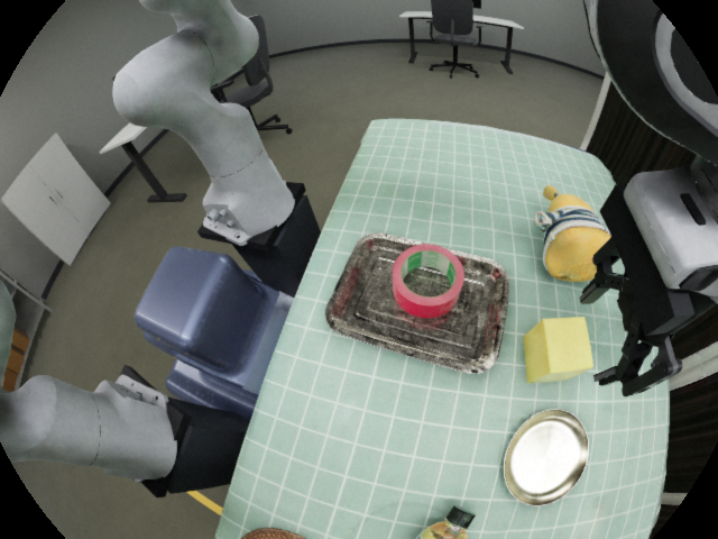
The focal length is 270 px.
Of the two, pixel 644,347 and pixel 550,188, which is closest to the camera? Pixel 644,347
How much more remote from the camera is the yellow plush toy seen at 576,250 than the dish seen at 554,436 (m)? Around 0.048 metres
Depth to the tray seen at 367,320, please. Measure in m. Around 0.396 metres
